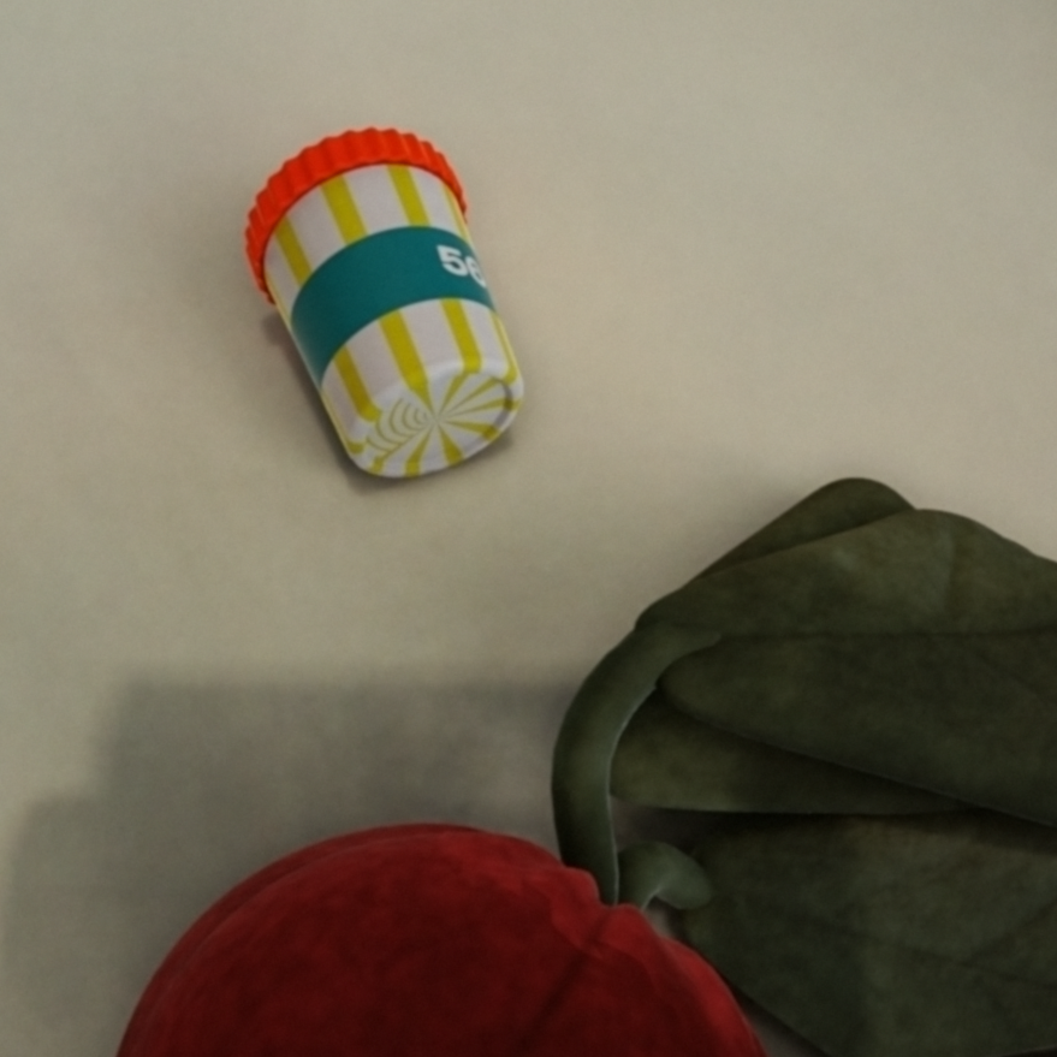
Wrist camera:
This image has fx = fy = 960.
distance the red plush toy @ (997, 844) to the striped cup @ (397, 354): 0.120 m.
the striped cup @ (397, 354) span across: 0.036 m.
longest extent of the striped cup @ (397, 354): 0.055 m.
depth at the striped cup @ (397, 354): 0.160 m.
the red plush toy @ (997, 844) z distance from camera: 0.141 m.
